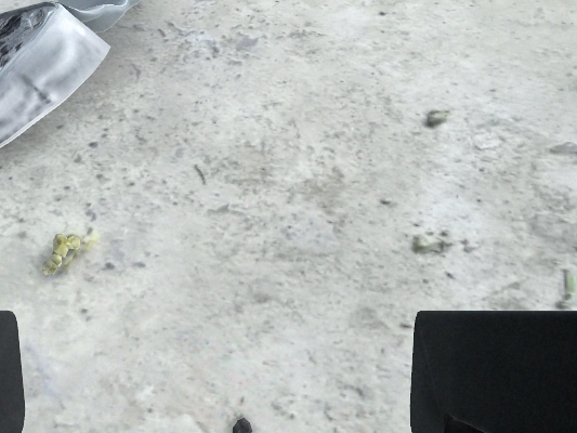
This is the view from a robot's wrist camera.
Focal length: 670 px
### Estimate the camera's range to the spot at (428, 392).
Somewhere near 7.2 centimeters.

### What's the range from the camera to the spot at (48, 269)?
Depth: 66.6 centimeters.

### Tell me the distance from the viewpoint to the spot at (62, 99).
Roughly 74.1 centimeters from the viewpoint.

